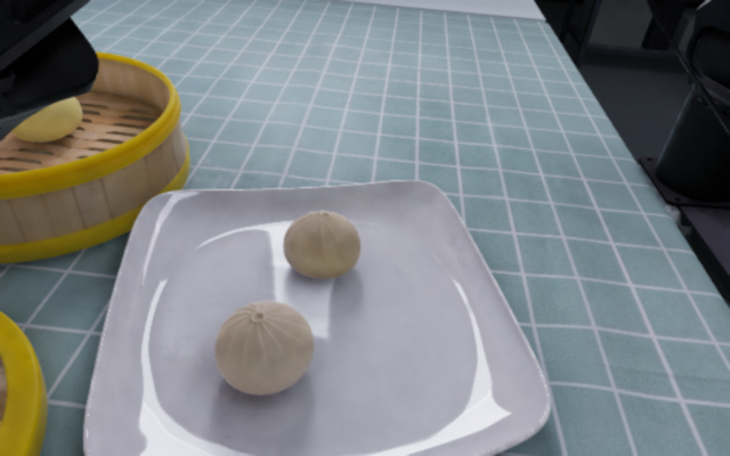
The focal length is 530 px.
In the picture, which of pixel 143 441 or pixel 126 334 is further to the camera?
pixel 126 334

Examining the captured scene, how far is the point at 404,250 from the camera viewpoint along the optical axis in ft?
1.262

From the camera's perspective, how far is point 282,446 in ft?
0.853

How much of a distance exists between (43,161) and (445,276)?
0.318m

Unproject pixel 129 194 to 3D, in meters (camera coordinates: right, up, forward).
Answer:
(-0.169, 0.024, 0.377)

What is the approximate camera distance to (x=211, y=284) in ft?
1.129

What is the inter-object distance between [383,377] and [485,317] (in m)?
0.079

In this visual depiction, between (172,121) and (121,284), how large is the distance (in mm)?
143

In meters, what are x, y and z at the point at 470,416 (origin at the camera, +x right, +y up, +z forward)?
(0.055, -0.099, 0.276)

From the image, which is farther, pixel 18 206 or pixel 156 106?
pixel 156 106

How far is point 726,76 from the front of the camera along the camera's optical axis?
430 mm

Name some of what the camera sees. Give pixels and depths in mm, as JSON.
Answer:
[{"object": "bun", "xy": [245, 344], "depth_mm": 260}]

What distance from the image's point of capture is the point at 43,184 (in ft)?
1.080

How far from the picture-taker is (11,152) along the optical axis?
16.28 inches

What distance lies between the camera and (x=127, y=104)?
48.9 centimetres

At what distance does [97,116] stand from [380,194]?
0.866 ft

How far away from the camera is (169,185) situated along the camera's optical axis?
1.348 ft

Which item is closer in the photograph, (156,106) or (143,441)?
(143,441)
